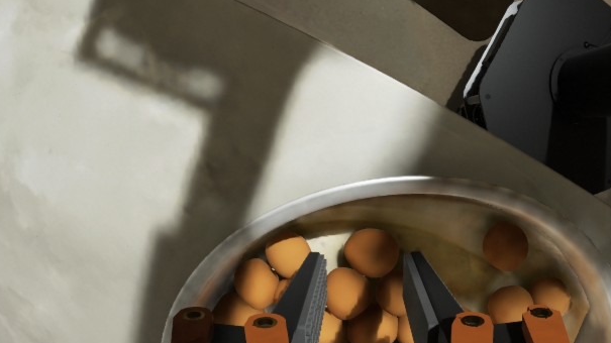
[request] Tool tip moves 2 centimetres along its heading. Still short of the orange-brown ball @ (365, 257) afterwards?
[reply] yep
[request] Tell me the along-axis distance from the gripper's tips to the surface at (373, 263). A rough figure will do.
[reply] 0.03 metres
